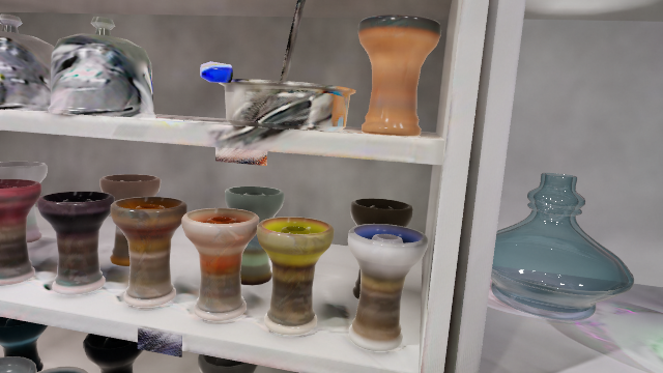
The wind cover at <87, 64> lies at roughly 32.9 cm from the camera.
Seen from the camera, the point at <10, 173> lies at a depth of 48.5 cm.
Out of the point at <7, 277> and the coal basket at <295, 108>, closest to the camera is the coal basket at <295, 108>.
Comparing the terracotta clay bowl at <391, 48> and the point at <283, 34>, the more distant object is the point at <283, 34>.
